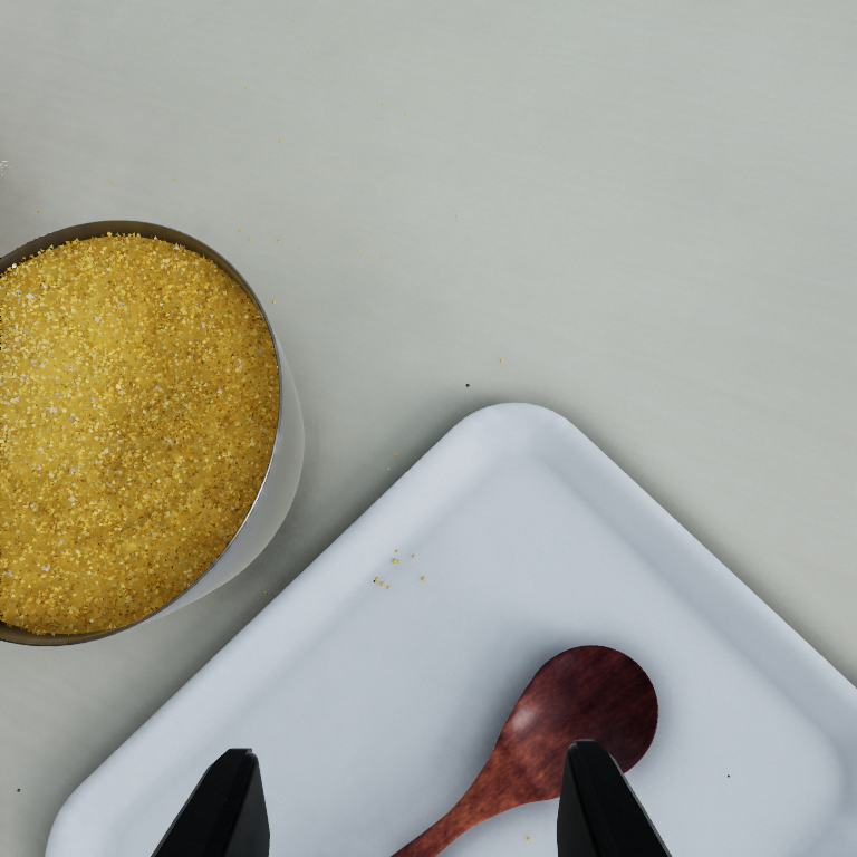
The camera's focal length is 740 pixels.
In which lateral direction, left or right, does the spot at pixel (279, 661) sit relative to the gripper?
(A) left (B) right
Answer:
A
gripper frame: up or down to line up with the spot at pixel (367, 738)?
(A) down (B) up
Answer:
A
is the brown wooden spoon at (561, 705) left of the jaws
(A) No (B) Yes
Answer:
A
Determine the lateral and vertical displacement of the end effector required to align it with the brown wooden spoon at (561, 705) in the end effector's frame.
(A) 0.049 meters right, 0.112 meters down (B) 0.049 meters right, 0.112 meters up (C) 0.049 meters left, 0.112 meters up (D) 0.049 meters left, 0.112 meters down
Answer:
A
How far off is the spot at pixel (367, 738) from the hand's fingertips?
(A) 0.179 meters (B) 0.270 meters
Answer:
A
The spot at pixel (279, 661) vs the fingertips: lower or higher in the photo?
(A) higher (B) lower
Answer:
A
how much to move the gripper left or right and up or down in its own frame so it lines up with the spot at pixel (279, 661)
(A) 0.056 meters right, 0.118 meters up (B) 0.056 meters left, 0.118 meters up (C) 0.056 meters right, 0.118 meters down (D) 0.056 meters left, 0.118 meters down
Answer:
D
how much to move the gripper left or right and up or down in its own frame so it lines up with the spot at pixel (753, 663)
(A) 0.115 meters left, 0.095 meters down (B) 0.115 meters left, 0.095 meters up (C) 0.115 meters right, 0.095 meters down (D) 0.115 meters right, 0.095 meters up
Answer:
C
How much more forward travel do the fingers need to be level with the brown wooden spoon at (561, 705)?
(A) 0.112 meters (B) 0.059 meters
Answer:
A
